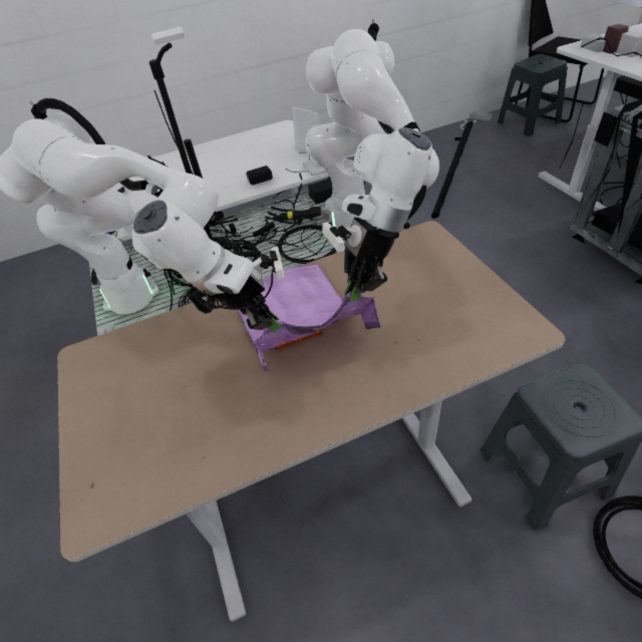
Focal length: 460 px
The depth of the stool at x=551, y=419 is 4.8 feet.
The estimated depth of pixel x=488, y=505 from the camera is 5.7 feet.
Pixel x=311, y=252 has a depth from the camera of 5.5 feet.
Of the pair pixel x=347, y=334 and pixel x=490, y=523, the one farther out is pixel x=490, y=523.
